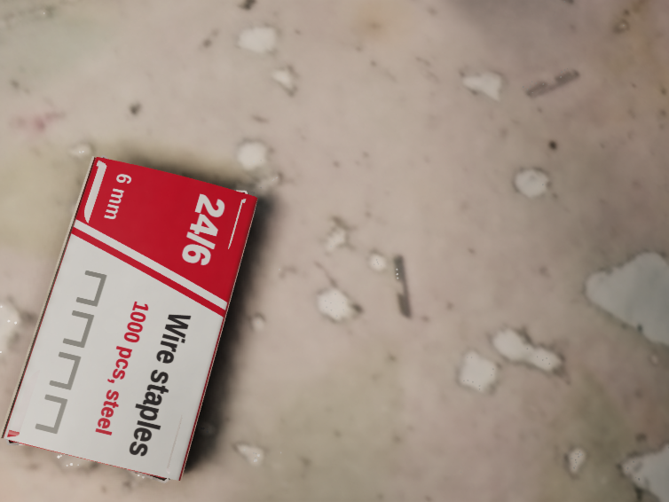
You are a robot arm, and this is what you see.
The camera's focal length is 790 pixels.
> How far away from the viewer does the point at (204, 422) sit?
146 mm.
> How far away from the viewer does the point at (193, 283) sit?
137 mm.
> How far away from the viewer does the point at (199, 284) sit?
137 mm.
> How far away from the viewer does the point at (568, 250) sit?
159 mm.
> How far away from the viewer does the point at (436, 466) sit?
147 mm.
